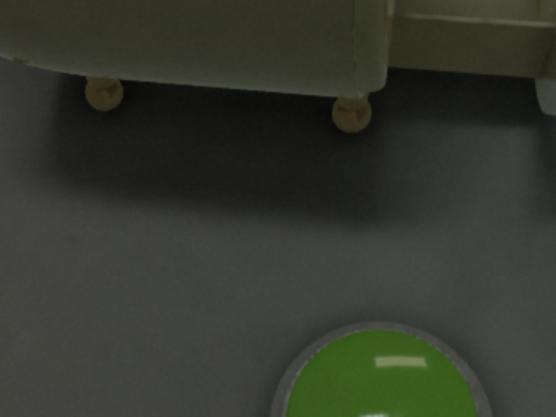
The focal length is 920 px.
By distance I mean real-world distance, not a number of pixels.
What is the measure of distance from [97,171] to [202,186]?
1.97 inches

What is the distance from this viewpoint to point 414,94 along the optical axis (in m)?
0.419

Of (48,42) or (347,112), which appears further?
(347,112)

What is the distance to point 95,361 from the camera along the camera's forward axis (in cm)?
38.4

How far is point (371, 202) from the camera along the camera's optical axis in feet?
1.314

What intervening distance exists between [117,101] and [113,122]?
0.011 metres

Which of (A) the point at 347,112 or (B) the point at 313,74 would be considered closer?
(B) the point at 313,74

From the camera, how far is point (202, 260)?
397 millimetres

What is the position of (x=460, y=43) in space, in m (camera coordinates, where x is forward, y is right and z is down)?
(0.364, 0.072, -0.065)

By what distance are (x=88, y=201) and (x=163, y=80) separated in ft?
0.288

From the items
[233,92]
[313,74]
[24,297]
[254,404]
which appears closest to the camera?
[313,74]

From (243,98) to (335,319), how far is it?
0.114 meters

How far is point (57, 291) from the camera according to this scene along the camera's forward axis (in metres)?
0.397

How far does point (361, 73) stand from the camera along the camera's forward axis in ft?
1.014

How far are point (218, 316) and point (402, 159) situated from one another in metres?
0.107

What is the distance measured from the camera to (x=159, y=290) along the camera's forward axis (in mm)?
393

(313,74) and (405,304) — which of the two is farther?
(405,304)

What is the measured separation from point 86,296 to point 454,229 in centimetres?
16.0

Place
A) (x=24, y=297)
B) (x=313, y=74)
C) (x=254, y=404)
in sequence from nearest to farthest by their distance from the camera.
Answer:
1. (x=313, y=74)
2. (x=254, y=404)
3. (x=24, y=297)

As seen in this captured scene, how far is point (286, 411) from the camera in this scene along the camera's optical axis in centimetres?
34.2

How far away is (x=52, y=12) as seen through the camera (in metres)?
0.298

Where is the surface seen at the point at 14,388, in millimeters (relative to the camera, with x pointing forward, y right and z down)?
(383, -110, 75)

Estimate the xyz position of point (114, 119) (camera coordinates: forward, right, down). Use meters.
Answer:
(0.428, -0.077, -0.042)
